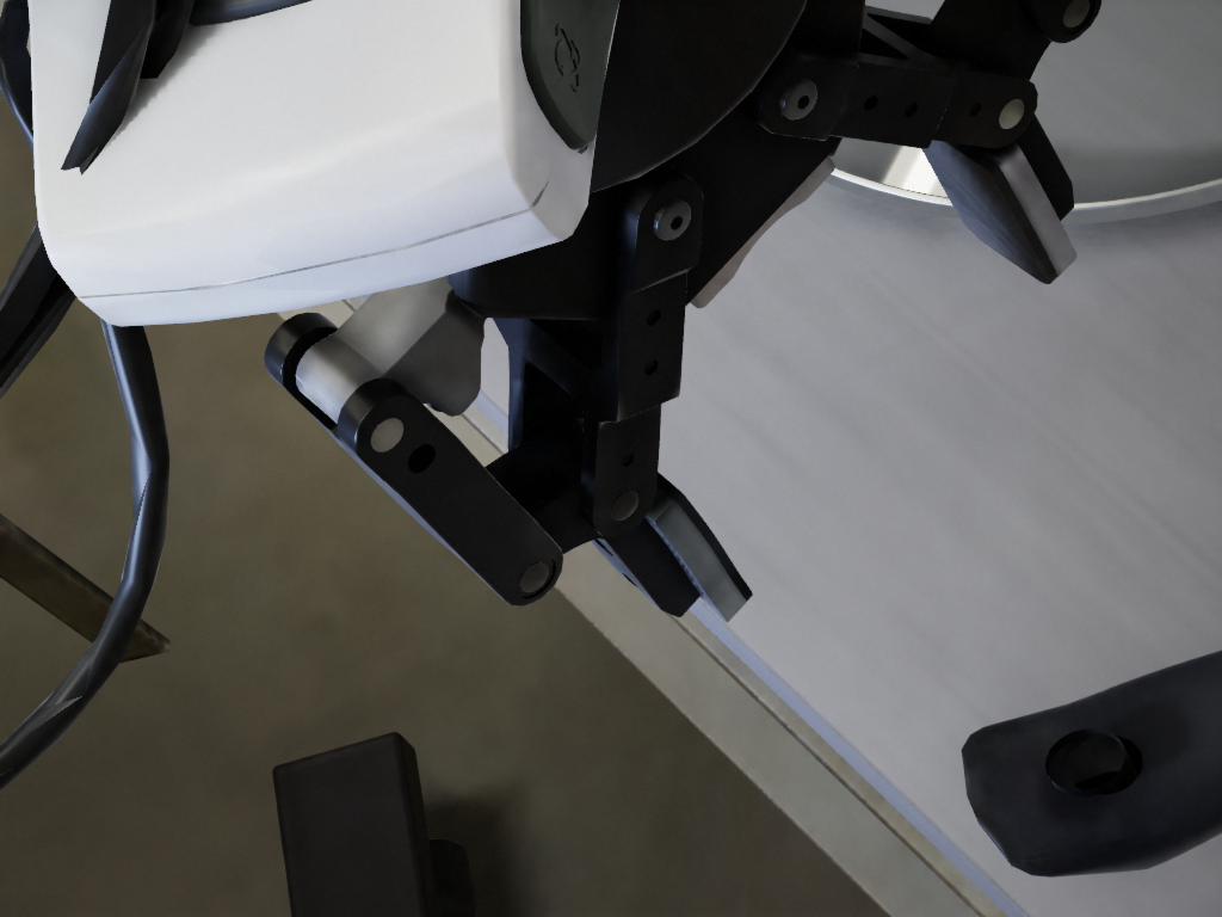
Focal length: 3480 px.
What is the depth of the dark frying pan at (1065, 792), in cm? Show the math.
Actual size: about 3.2 cm
Opposite edges: (1085, 697), (1142, 870)
Size in pixels = sqrt((1142 - 1085)^2 + (870 - 697)^2) = 182 px
Depth = focal length * actual size / size in pixels = 3480 * 3.2 / 182 = 61.2 cm
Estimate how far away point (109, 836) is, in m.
1.829
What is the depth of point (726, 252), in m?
0.522
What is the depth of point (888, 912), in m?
1.550
